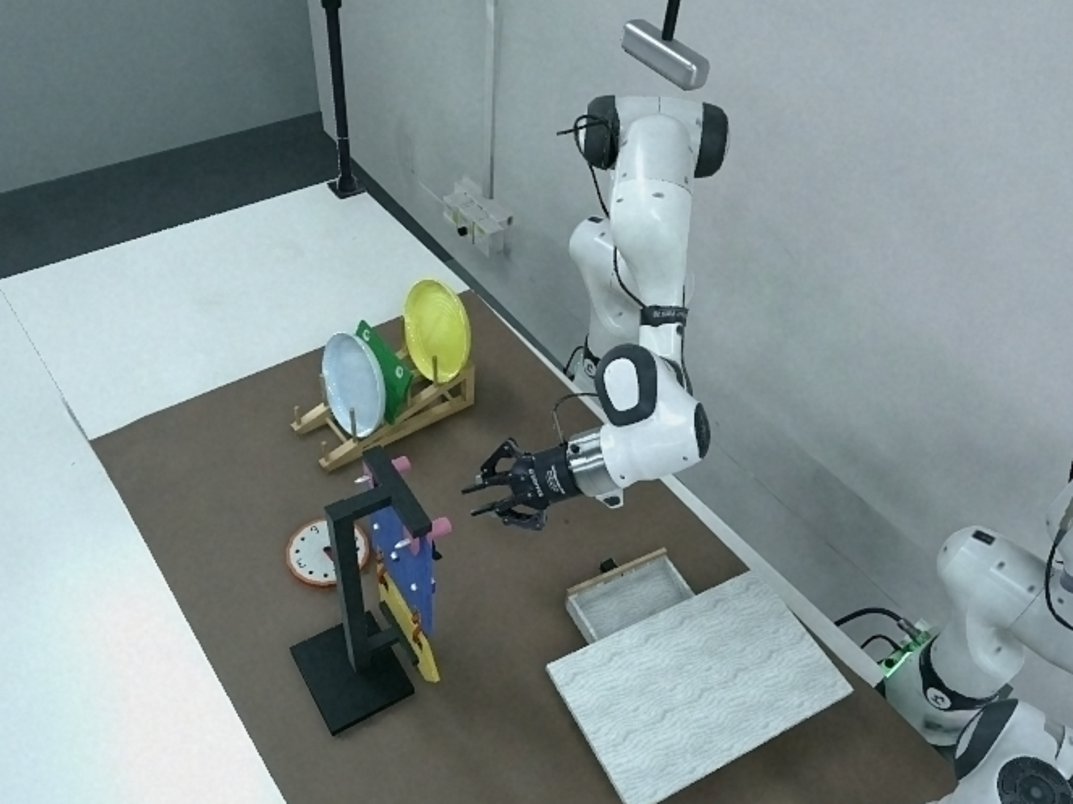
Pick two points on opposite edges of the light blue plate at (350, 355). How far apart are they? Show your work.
Actual size ≈ 18.3 cm
Edges: (344, 331), (364, 436)
Apparent size = √((364 - 344)² + (436 - 331)²) = 107 px
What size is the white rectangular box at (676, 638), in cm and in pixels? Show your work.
Actual size ≈ 34.3 cm
Edges: (632, 561), (742, 754)
Apparent size = √((742 - 632)² + (754 - 561)²) = 222 px
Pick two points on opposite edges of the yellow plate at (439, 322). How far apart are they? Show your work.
Actual size ≈ 18.6 cm
Edges: (431, 278), (443, 383)
Apparent size = √((443 - 431)² + (383 - 278)²) = 106 px
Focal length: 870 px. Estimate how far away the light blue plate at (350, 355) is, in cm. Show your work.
Depth = focal length × actual size / apparent size = 870 × 18.3 / 107 = 148.8 cm
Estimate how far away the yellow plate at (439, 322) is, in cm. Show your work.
Depth = focal length × actual size / apparent size = 870 × 18.6 / 106 = 152.7 cm
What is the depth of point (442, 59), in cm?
263.5
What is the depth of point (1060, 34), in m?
1.27
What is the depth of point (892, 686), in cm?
143.0
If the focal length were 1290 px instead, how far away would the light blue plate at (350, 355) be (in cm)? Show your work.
Depth = focal length × actual size / apparent size = 1290 × 18.3 / 107 = 220.6 cm
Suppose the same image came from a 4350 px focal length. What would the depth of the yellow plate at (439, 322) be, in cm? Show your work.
Depth = focal length × actual size / apparent size = 4350 × 18.6 / 106 = 763.3 cm
